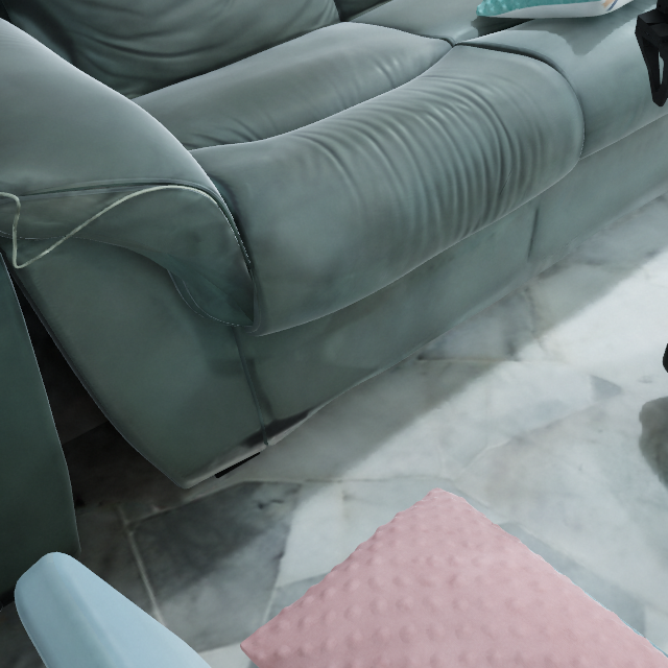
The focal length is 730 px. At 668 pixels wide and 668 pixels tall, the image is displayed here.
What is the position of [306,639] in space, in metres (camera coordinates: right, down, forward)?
(-0.021, 0.235, 0.565)

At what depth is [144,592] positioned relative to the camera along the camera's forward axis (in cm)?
101.0

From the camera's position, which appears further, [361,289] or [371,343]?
[371,343]

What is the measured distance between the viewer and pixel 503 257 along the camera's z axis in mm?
1245

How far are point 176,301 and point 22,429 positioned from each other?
0.228 m

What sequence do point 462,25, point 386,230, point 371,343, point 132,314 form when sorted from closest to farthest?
1. point 132,314
2. point 386,230
3. point 371,343
4. point 462,25

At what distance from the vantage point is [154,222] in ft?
2.441

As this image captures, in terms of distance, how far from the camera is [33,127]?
0.734 m

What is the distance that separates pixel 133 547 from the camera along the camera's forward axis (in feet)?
3.486

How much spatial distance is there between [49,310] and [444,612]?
0.508 m

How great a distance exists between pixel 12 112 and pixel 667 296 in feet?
3.680

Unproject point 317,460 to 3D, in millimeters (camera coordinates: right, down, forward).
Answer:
(-25, 198, 1145)

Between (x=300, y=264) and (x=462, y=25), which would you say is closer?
(x=300, y=264)

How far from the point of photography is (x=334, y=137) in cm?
93.8

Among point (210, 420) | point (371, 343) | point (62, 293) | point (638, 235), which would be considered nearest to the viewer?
point (62, 293)

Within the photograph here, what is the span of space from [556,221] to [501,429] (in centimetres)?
39.6

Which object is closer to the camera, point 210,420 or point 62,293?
point 62,293

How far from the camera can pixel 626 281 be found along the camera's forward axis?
138.4 centimetres

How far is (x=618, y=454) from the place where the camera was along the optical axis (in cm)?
110.6

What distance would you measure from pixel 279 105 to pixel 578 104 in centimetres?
43.3

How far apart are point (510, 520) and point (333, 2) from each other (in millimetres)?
985

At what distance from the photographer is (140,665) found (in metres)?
0.301

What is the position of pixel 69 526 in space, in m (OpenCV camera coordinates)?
(-0.350, 0.255, 0.972)
